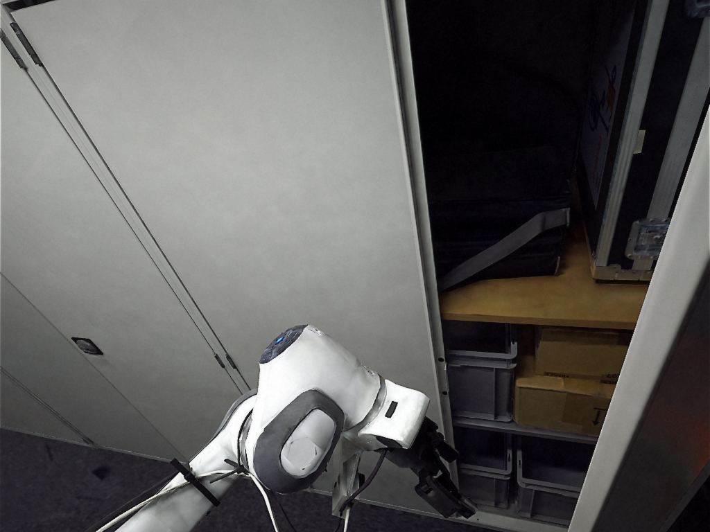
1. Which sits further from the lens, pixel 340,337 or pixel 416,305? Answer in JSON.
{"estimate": "pixel 340,337"}
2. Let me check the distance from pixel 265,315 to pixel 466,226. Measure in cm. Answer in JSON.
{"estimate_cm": 54.9}
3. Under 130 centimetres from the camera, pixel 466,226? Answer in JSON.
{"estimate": true}
